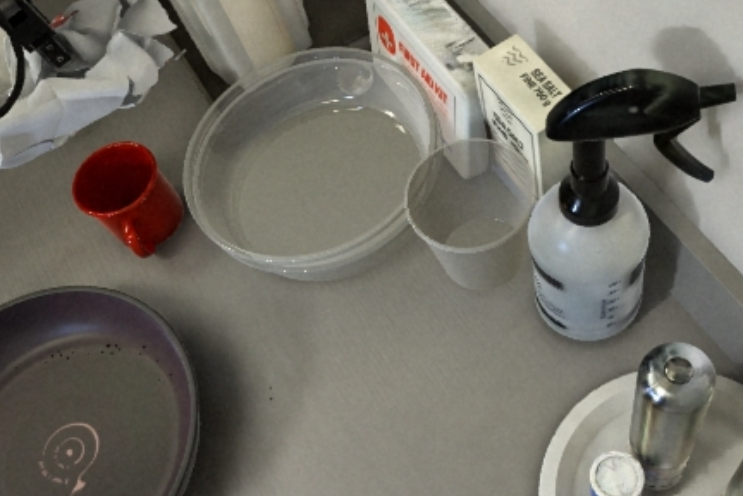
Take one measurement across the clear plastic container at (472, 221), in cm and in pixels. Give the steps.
Actual span ~ 13.8 cm
Edges: (453, 280), (481, 137)
Span in pixels = sqrt((481 - 453)**2 + (280 - 137)**2) = 146 px
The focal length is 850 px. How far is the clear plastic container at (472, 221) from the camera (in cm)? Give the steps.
Distance from the camera = focal length * actual span / span in pixels = 850 * 13.8 / 146 = 80.3 cm
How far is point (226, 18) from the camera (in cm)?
89.2
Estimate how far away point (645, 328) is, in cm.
78.6
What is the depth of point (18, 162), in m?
0.679
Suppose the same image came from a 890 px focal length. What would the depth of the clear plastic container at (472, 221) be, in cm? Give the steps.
Distance from the camera = focal length * actual span / span in pixels = 890 * 13.8 / 146 = 84.1 cm
